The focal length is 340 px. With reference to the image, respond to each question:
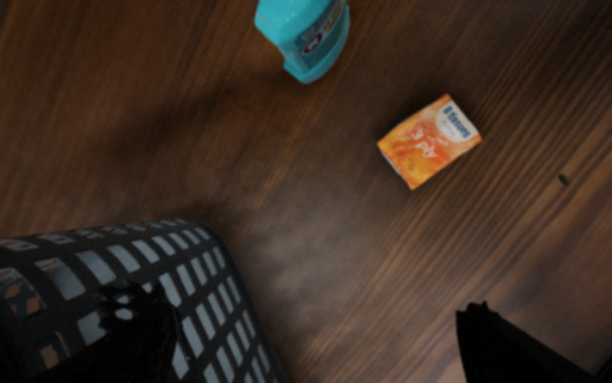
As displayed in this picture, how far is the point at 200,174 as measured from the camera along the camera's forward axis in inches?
14.63

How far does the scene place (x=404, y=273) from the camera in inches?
13.49

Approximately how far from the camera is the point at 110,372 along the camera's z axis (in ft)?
0.227

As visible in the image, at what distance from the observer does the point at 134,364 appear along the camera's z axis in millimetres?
78

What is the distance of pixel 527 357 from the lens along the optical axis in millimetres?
65

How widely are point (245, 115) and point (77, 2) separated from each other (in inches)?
9.24

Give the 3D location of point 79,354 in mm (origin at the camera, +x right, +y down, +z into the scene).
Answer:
(-47, 34, 70)

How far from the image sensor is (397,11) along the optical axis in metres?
0.320

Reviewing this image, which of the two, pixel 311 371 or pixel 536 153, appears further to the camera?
pixel 311 371

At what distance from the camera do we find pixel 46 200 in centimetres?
41.1

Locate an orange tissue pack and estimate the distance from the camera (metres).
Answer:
(426, 128), 0.306 metres

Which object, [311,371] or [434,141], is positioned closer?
[434,141]

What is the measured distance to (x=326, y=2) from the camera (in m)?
0.210

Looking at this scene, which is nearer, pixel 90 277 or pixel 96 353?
pixel 96 353

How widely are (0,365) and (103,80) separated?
1.134ft

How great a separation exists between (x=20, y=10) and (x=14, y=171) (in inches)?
7.47

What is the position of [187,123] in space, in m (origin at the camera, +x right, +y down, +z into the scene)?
(-0.130, -0.074, 0.369)

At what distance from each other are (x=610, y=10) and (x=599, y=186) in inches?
5.98
